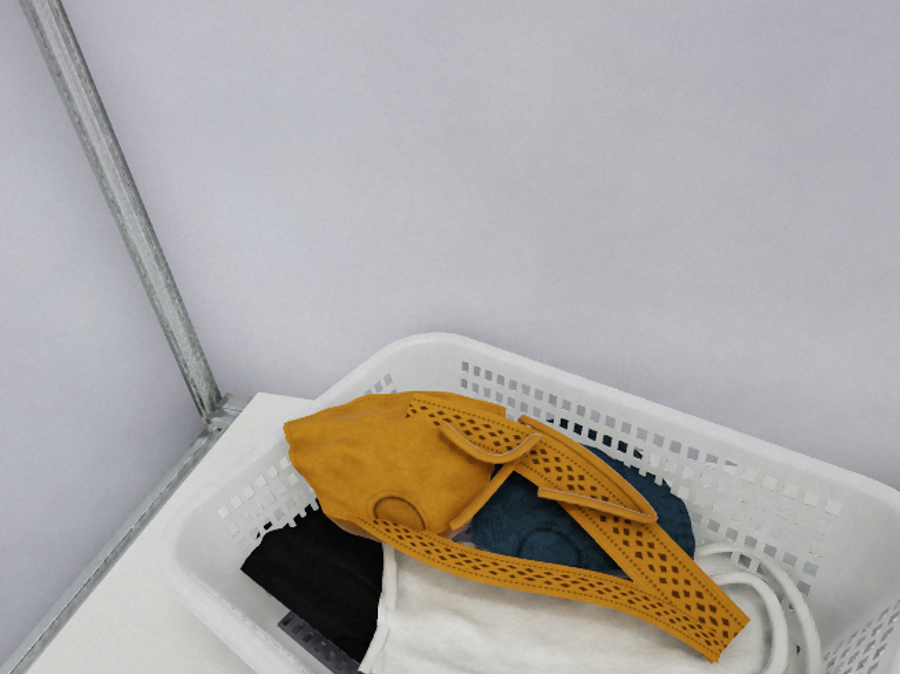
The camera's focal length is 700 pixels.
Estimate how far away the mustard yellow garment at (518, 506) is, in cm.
39.8
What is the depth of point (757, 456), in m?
0.38
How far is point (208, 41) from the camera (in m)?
0.47
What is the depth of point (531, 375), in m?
0.47
